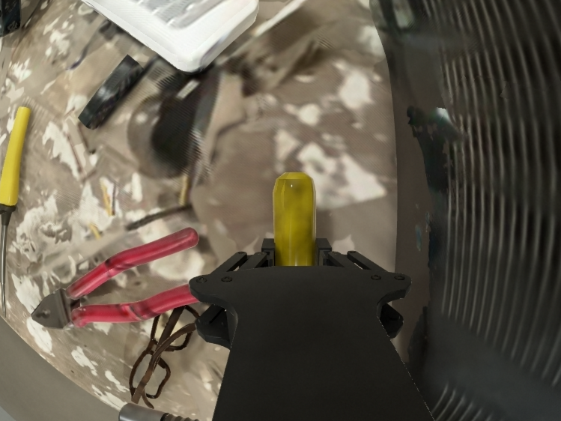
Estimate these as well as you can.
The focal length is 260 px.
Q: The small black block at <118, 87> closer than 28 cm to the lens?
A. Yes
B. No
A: A. Yes
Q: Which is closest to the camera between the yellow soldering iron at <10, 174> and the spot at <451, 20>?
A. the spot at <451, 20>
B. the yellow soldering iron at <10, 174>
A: A. the spot at <451, 20>
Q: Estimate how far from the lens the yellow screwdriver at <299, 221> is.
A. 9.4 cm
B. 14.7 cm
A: B. 14.7 cm
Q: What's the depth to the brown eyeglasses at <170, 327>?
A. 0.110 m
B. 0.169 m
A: B. 0.169 m
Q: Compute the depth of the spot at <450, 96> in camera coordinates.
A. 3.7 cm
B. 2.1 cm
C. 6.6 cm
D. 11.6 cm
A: D. 11.6 cm
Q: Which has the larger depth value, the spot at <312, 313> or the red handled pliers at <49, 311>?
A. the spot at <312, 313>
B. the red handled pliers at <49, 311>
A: B. the red handled pliers at <49, 311>
